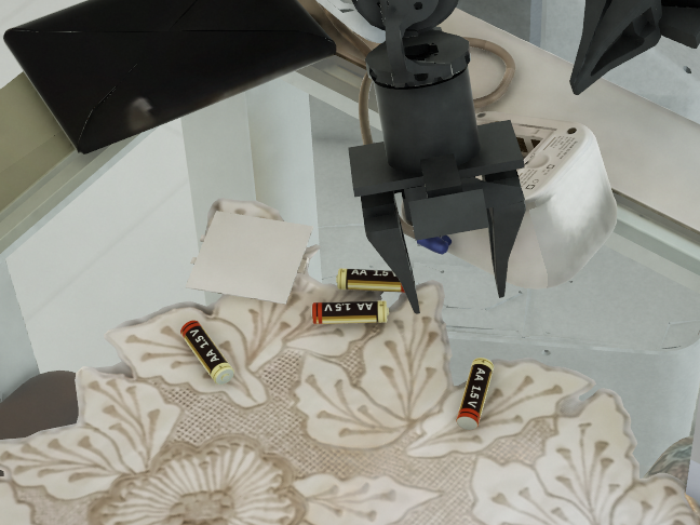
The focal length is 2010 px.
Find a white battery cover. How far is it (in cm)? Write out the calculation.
Location: (267, 253)
Edge pixels: (200, 249), (307, 266)
Span in the image = sqrt((307 - 200)^2 + (266 - 249)^2) = 108 px
Physical span: about 7.4 cm
Depth = focal length * physical span / span in the image = 2010 * 7.4 / 108 = 137.7 cm
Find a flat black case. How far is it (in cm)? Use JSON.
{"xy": [193, 23], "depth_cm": 150.4}
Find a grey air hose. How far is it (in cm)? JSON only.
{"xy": [481, 102], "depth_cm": 145.8}
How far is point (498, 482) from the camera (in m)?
1.228
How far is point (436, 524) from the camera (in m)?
1.208
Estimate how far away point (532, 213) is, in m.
1.301
